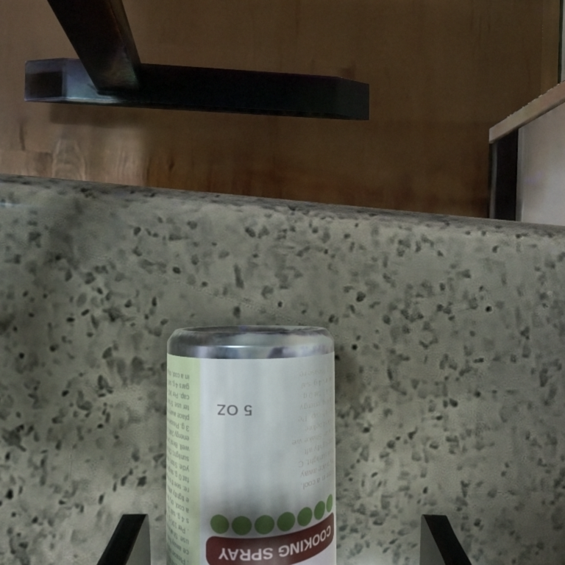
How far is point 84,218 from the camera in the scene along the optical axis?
18.0 cm

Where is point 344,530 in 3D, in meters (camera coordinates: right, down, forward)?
(0.023, 0.093, 0.189)

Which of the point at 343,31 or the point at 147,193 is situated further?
the point at 343,31

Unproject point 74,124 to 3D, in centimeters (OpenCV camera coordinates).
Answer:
(-42.2, -32.0, 101.9)

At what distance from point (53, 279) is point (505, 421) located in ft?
0.592

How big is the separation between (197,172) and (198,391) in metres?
0.963

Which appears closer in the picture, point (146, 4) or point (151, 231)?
point (151, 231)

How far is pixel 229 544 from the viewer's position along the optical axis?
5.21 inches

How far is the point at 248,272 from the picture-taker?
18.8cm

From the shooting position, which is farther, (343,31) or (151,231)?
(343,31)

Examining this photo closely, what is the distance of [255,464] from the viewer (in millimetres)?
133

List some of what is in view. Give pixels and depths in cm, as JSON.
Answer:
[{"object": "can", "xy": [260, 387], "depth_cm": 13.4}]

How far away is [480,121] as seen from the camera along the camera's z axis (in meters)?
1.152

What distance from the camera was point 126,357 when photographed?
0.180 meters

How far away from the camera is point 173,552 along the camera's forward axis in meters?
0.143

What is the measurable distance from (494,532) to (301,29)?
1113mm

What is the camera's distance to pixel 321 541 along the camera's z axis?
0.466 feet

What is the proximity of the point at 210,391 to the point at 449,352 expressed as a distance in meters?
0.106
